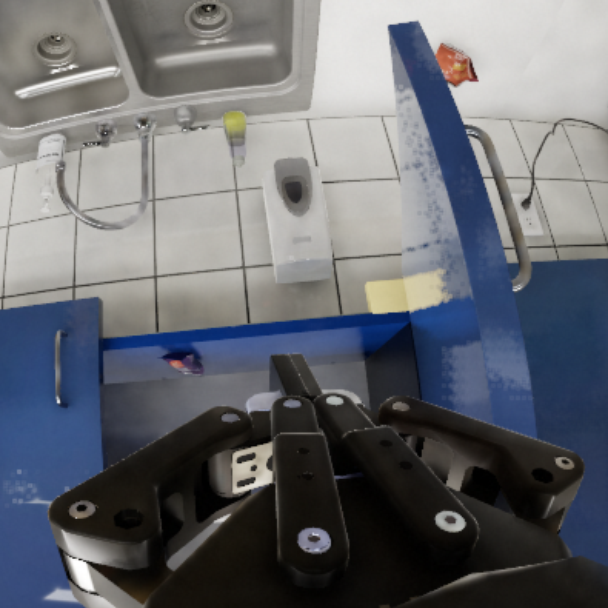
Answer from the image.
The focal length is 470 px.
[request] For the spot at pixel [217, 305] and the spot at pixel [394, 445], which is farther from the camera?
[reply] The spot at pixel [217, 305], I'd say.
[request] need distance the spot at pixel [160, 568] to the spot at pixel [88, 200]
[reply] Roughly 115.8 centimetres in a straight line.
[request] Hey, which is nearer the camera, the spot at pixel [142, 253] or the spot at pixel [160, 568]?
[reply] The spot at pixel [160, 568], by the look of it.
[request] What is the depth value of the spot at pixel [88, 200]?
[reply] Approximately 106.6 centimetres.
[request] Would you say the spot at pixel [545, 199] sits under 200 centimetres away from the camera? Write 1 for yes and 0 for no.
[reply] 1
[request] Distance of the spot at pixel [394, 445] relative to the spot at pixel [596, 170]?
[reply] About 148.9 centimetres, straight-line.
